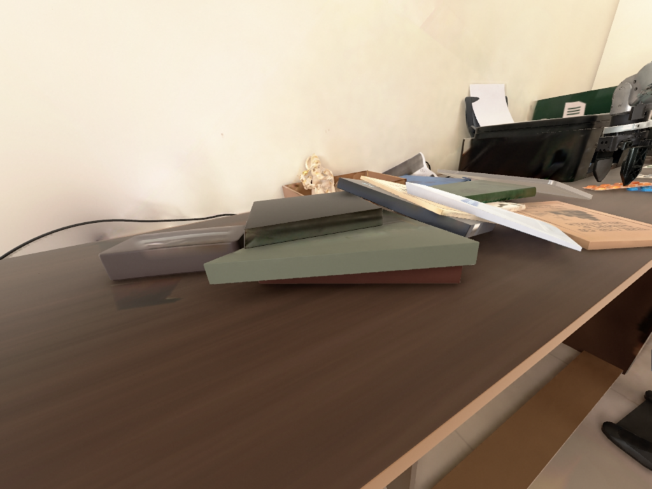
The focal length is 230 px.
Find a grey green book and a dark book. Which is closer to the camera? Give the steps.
Grey green book: at (275, 261), depth ~ 22.5 cm
Dark book: at (351, 210), depth ~ 28.5 cm
Compare the depths: 22.5 < 28.5
Closer to the camera: grey green book
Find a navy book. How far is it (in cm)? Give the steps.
Location: (388, 202)
Edge pixels: (337, 183), (486, 232)
Apparent span = sqrt((486 - 337)**2 + (232 - 183)**2) = 157 px
Real span ~ 23.0 cm
Depth = focal length * real span / apparent span = 230 * 23.0 / 157 = 33.7 cm
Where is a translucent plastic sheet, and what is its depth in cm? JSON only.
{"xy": [553, 185], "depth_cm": 40.8}
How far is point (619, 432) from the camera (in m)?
0.683
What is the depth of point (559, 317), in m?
0.186
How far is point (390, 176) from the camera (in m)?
0.630
